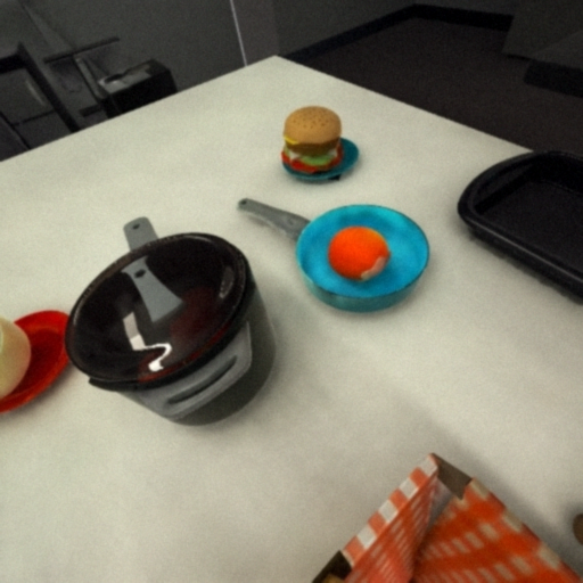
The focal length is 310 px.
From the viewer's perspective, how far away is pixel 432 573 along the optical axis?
0.455ft

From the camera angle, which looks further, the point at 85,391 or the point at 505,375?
the point at 85,391

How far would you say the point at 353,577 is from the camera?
0.101 meters

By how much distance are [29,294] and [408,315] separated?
391 millimetres

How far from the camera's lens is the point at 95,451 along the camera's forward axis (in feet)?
0.733

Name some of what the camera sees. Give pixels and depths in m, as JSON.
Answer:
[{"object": "dark grey pot", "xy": [241, 353], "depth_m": 0.157}, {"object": "orange-red rounded toy", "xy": [354, 257], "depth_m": 0.248}, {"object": "pot lid", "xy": [118, 330], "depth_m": 0.161}, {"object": "toy hamburger", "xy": [302, 153], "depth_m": 0.361}]

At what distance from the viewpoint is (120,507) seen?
200mm

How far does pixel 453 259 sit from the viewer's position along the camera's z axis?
28.3cm

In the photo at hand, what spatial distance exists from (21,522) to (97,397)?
0.274 ft

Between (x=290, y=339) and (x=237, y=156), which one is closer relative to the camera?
(x=290, y=339)

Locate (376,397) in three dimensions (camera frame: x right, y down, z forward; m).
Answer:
(0.061, 0.076, 0.219)

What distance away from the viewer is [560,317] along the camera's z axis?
9.29 inches

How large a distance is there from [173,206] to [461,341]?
0.356m

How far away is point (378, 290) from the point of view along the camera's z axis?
27.1 centimetres

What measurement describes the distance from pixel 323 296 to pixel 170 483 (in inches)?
6.78

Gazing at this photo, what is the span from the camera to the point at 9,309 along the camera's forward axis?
0.323 m

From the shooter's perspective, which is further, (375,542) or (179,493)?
(179,493)

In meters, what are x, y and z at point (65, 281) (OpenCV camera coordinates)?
(-0.249, -0.011, 0.337)
